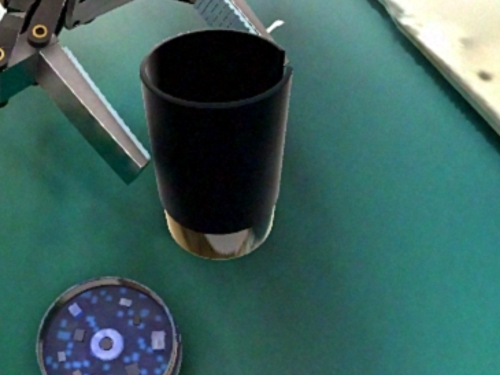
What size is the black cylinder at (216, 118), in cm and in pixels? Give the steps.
Actual size ≈ 11.2 cm
Opposite edges: (216, 28), (216, 260)
Size in pixels = 260 - 28 = 232 px
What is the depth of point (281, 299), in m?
0.21
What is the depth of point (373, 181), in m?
0.27
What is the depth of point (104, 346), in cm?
16.6
